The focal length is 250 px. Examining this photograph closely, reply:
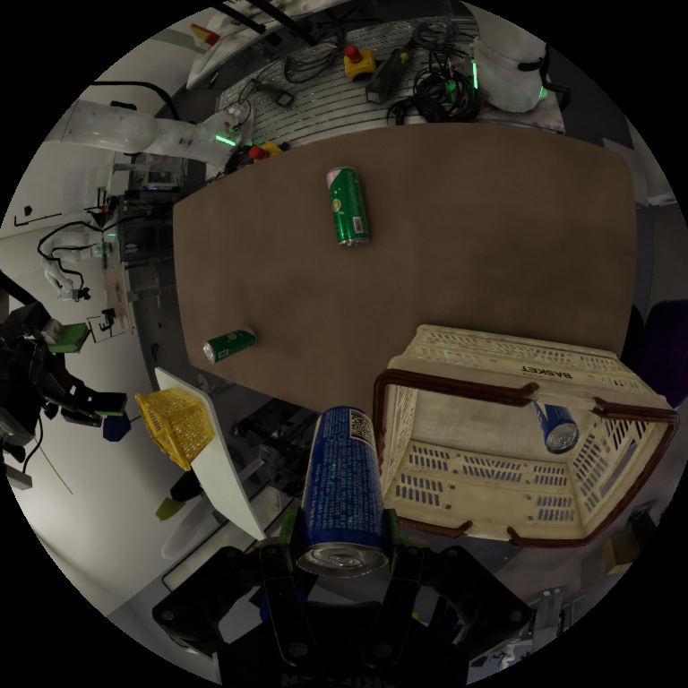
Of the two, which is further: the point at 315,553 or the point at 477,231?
the point at 477,231

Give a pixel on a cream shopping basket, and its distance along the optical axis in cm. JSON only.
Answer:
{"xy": [484, 376], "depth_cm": 21.3}

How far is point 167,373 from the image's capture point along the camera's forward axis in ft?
3.21

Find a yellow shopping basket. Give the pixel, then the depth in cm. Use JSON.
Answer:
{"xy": [154, 408], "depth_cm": 69.2}

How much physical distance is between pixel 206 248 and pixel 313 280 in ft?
1.26

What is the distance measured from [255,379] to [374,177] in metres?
0.57

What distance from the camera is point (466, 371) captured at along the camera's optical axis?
0.23 meters

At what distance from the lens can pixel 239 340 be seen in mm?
549

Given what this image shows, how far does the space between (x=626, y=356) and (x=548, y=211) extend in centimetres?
76.5

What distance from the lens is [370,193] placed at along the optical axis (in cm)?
37.4

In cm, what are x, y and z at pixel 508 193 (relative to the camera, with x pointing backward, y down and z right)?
(-27.4, -23.0, 25.1)

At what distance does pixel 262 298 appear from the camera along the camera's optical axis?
0.55 m

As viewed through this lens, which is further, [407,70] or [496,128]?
[407,70]

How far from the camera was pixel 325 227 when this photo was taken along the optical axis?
43.2 centimetres

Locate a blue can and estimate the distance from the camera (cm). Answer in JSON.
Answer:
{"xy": [355, 513], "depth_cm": 11.0}

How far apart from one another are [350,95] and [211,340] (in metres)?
0.69

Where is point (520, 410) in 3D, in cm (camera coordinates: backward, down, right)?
(-35.7, 11.9, 31.3)

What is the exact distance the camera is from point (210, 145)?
0.50 m

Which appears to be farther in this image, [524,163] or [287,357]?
[287,357]

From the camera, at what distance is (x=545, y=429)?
0.798 ft
